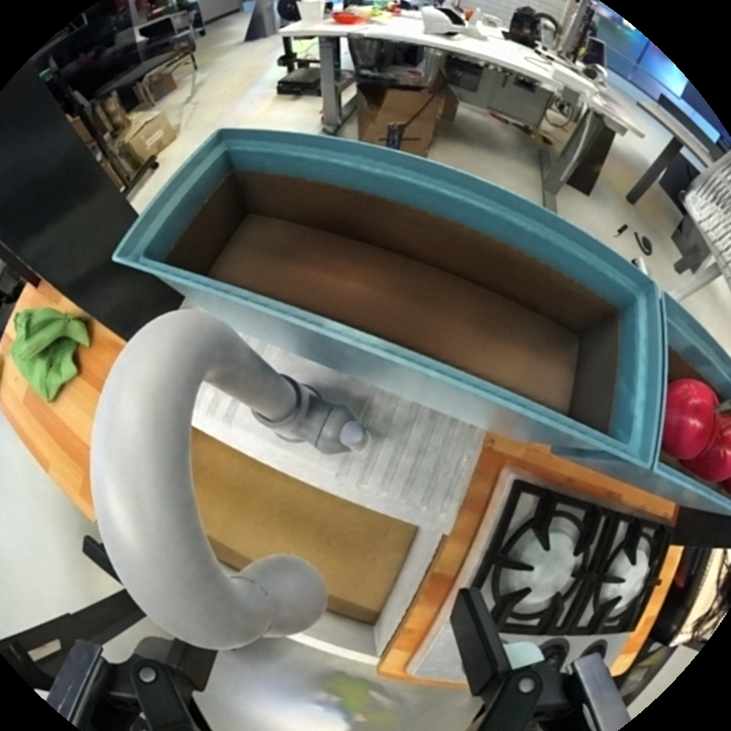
Give the depth of the teal planter box at [303, 267] relative to the camera.
The teal planter box at [303, 267] sits about 6.8 in away.
For this photo, is the red toy vegetables at [690, 408] or the green towel at [34, 346] closer to the camera?
The red toy vegetables, I think.
How far is the spot at [186, 327] from the teal planter box at [303, 267]?
I'd say 4.8 in.
Determine whether the tap lever at [331, 440] is located at a distance greater than 5 in from the camera. Yes or no?
yes
Which one's further back, the spot at [690, 435] or the spot at [186, 327]?
The spot at [690, 435] is more distant.
Camera-to-gray faucet at [144, 522] range?
Roughly 1.3 in from the viewpoint.
What's the distance from my viewpoint to the spot at [81, 349]?
It's roughly 10.2 in from the lens.
